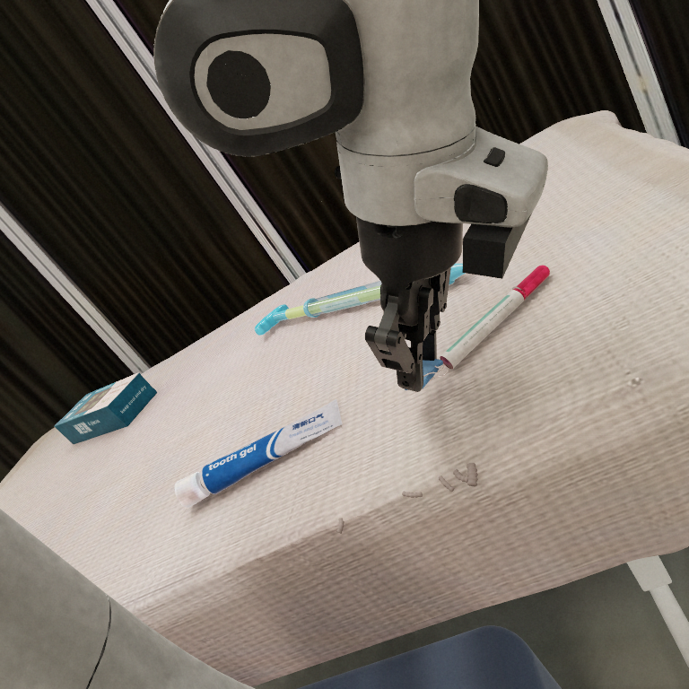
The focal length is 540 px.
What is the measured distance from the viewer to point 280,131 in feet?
0.94

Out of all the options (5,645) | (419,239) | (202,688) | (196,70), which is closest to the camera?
(5,645)

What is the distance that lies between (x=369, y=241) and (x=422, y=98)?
10.4 centimetres

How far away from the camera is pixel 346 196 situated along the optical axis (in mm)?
358

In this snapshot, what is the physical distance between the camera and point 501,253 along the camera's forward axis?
318mm

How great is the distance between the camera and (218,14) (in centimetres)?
25.7

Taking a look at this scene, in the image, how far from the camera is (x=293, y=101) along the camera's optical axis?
0.912 feet

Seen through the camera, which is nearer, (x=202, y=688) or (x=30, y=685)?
(x=30, y=685)

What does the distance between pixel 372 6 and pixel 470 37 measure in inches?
2.27

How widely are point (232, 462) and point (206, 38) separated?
413mm

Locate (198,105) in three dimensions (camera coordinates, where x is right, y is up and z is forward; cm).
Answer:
(-7.6, 12.5, 28.1)

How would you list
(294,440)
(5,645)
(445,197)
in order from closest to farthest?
(5,645)
(445,197)
(294,440)

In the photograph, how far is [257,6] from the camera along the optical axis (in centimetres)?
25.6

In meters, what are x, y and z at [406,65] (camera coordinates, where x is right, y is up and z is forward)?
(0.032, 0.144, 0.278)

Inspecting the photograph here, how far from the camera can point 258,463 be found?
1.830 ft

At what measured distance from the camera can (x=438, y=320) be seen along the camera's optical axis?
467 mm

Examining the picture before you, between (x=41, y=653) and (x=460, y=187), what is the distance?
29.3 cm

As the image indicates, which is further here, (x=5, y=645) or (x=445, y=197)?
(x=445, y=197)

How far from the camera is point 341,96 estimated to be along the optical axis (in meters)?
0.28

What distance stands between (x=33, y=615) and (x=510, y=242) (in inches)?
11.75

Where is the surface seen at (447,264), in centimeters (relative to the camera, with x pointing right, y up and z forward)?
(7.1, 5.6, 37.5)

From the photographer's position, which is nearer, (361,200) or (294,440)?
(361,200)
